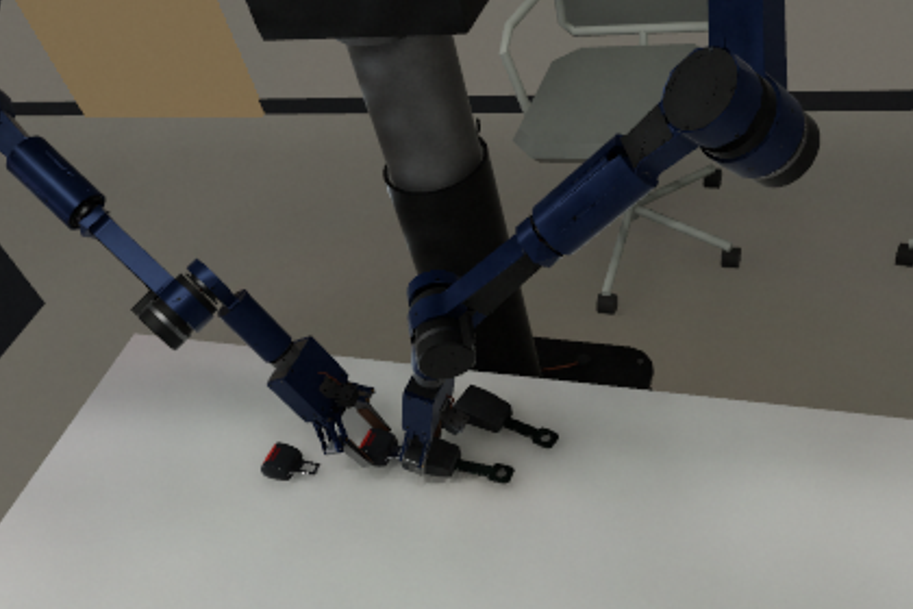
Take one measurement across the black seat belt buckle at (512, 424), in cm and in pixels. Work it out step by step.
Real size ≈ 15.6 cm
Edges: (459, 398), (554, 445)
Size in the image = √((554 − 459)² + (445 − 398)²) = 106 px
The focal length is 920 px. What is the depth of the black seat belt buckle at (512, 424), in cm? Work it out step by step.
Distance from the camera = focal length × real size / size in the image = 920 × 15.6 / 106 = 135.4 cm
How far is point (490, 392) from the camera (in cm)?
133.4
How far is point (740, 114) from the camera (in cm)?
76.4
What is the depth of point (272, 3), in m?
1.132
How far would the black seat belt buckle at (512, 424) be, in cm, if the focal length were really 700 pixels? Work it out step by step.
Distance from the camera = focal length × real size / size in the image = 700 × 15.6 / 106 = 103.0 cm
